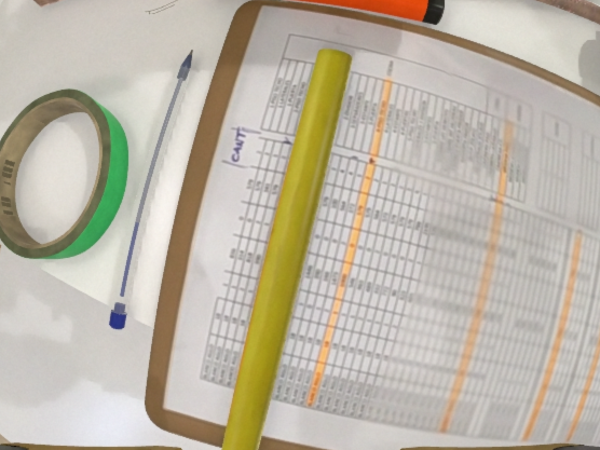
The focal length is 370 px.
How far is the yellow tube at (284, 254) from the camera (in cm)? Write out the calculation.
Real size ≈ 1.7 cm
Edge pixels: (266, 250), (305, 260)
Size in the image = √((305 - 266)² + (260 - 250)²) = 40 px
Distance from the camera = focal length · real size / size in the image = 370 · 1.7 / 40 = 15.7 cm
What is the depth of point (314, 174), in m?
0.155
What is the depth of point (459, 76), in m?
0.157
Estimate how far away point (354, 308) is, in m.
0.158
